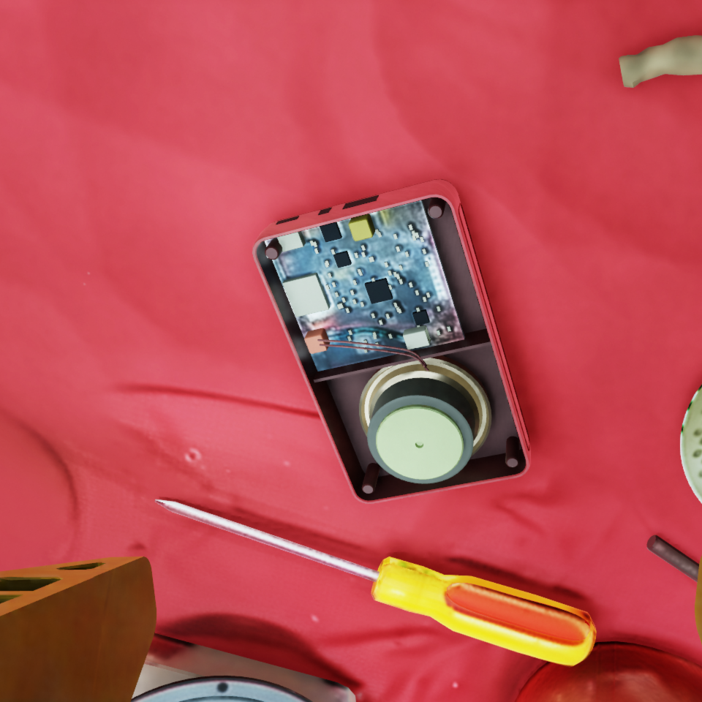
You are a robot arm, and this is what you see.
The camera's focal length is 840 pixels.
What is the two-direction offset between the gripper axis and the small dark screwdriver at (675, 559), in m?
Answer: 0.095 m right, 0.093 m down
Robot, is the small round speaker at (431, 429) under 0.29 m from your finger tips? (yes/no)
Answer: yes
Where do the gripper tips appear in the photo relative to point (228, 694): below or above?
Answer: above
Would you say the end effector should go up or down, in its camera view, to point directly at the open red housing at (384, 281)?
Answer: up
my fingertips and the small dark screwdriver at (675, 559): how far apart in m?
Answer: 0.213 m
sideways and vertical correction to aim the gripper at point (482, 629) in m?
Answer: 0.019 m right, 0.124 m down
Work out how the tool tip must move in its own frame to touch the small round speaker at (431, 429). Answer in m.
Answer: 0.001 m left, 0.027 m down, 0.140 m forward
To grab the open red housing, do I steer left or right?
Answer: left
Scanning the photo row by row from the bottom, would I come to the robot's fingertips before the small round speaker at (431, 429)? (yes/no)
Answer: yes
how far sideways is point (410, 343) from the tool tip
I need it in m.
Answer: 0.008 m left
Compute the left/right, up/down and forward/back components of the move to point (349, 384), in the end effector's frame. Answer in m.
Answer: 0.031 m left, 0.019 m down, 0.165 m forward
